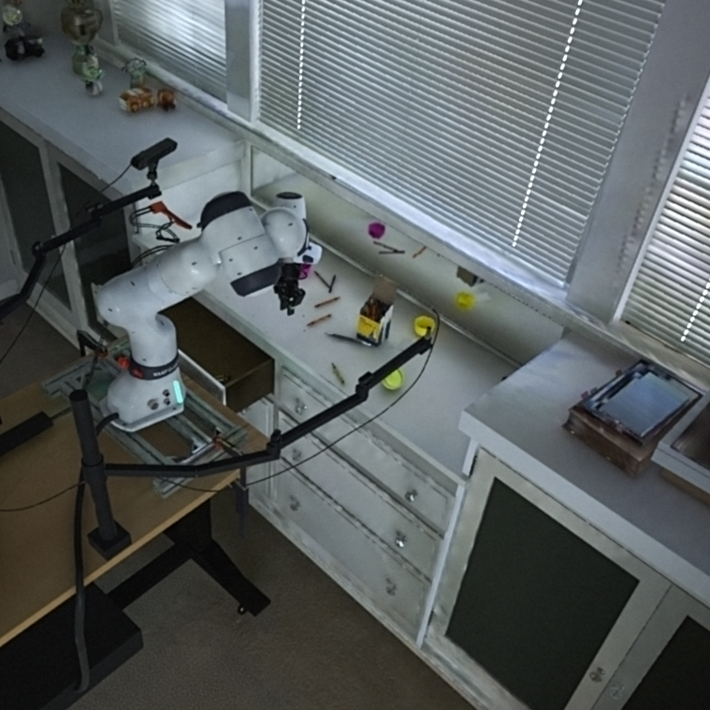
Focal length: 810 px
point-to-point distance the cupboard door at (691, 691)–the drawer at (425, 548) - 0.74 m
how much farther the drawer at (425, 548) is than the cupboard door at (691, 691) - 0.46 m
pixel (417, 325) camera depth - 2.39 m
